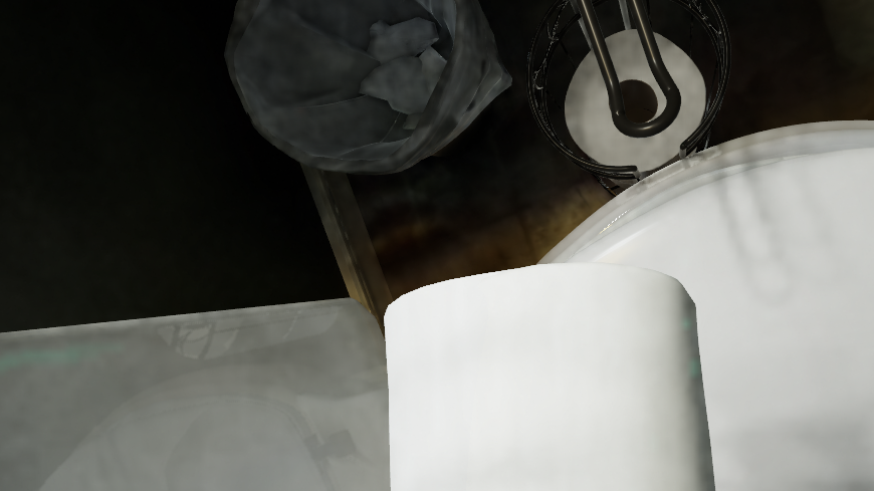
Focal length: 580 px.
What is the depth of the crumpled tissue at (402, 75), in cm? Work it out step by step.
Real size ≈ 6.6 cm
Edges: (388, 104), (412, 56)
Size in pixels = √((412 - 388)² + (104 - 56)²) = 54 px
Distance = focal length · real size / size in pixels = 580 · 6.6 / 54 = 70.9 cm
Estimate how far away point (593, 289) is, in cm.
10.4
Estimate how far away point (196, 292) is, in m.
0.617
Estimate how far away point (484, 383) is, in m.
0.104
